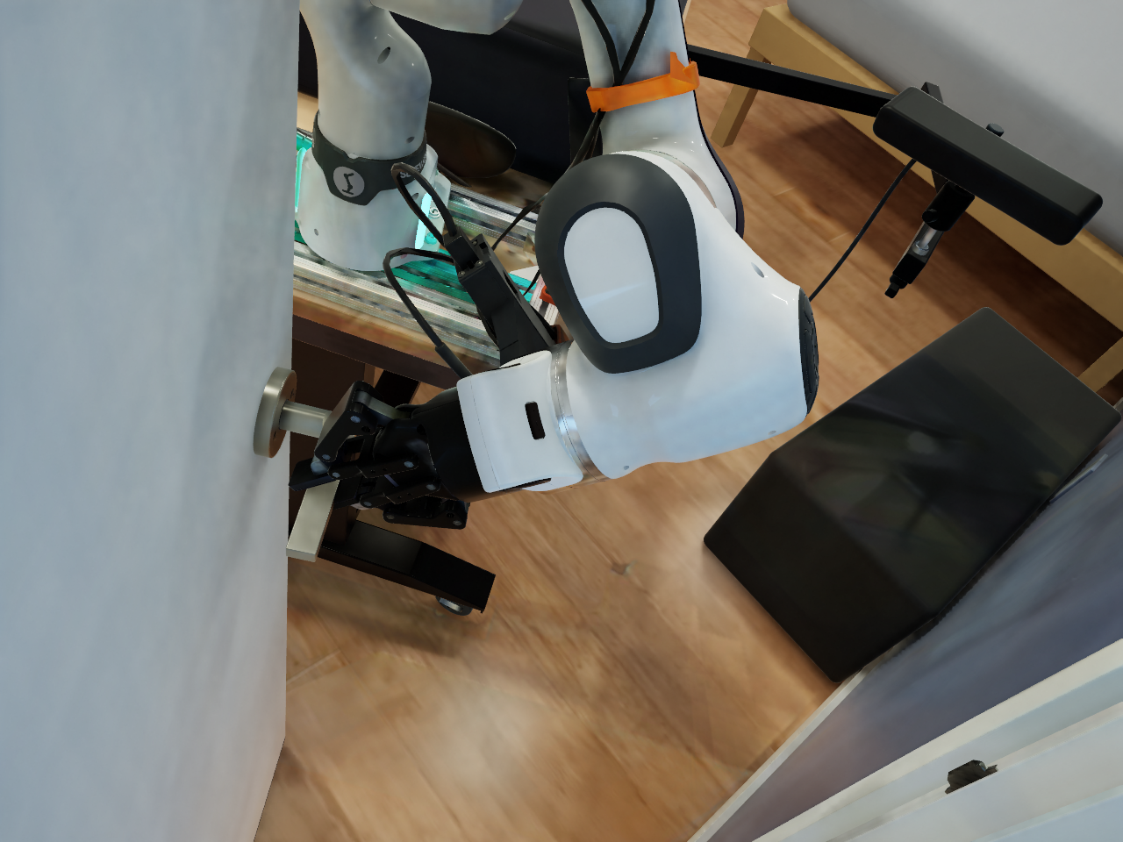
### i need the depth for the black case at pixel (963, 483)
Close to 163cm.

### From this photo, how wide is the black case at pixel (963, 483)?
Roughly 39cm.

